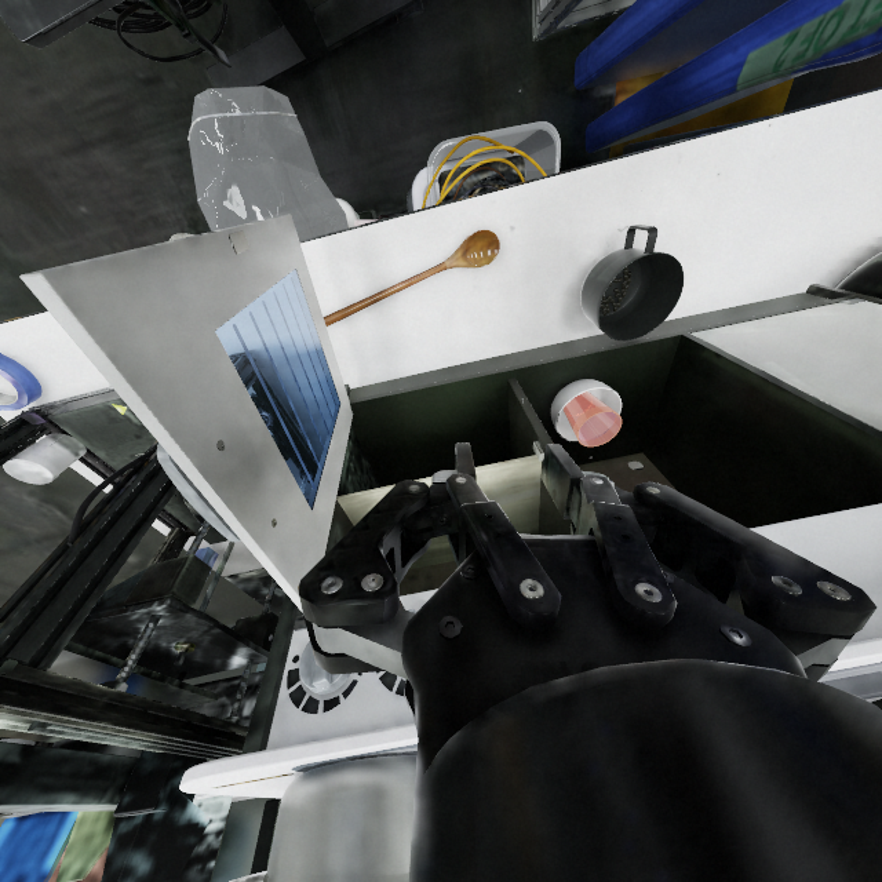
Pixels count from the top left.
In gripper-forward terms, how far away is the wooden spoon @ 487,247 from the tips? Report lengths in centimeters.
40.1

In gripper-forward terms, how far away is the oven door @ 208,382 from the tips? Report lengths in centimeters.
3.4

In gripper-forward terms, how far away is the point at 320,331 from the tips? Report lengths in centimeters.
29.3

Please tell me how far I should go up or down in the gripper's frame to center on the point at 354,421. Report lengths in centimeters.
down: 11.3

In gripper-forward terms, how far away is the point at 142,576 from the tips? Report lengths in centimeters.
9.5

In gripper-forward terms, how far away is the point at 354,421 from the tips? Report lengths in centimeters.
37.7

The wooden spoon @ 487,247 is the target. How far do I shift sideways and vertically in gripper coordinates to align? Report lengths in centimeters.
right: 2.8; up: 15.9

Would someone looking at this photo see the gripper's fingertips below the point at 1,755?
no

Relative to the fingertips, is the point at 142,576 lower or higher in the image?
lower

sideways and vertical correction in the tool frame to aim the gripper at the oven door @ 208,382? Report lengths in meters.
left: 0.178; up: 0.033

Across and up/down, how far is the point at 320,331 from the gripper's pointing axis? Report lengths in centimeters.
left: 20.4; up: 4.5

